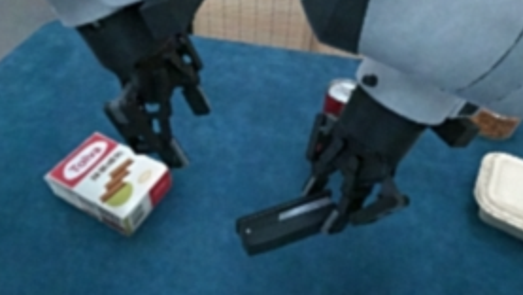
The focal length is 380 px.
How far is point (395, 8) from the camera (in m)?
0.200
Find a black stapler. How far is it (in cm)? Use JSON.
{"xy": [284, 227], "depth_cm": 41.7}
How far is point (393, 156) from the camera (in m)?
0.354
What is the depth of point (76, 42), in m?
0.930
